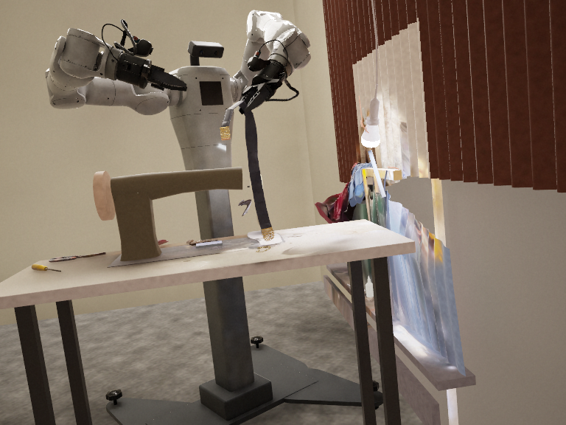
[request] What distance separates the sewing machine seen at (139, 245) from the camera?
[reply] about 4.9 feet
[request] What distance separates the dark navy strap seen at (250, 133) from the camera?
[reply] about 4.5 feet
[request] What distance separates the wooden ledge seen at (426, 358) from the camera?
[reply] about 4.6 feet
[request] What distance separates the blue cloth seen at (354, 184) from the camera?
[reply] about 6.5 feet
